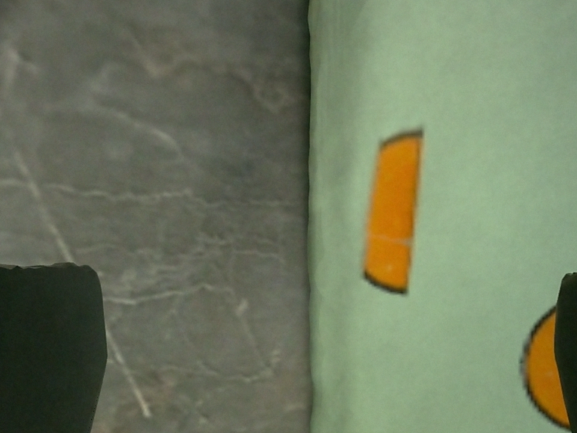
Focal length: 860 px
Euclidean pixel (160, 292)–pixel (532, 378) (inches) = 3.3
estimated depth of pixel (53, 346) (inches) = 3.2
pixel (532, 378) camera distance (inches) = 7.5
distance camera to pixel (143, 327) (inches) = 7.3
